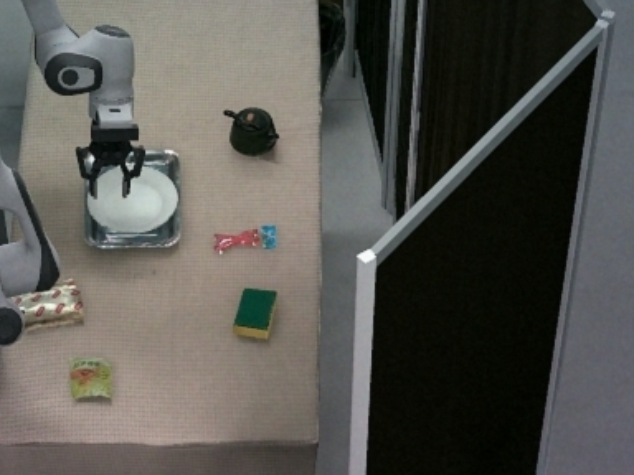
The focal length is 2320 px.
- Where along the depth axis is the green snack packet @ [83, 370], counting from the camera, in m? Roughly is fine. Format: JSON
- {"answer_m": 4.4}
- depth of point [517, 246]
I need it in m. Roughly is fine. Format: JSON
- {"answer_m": 3.8}
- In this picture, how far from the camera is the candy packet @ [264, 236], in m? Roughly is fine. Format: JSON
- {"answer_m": 4.7}
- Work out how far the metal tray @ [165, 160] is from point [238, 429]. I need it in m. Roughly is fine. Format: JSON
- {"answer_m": 0.7}
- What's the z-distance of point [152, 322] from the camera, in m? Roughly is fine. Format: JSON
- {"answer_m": 4.5}
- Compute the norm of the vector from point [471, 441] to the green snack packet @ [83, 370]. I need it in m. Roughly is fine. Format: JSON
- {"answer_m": 0.8}
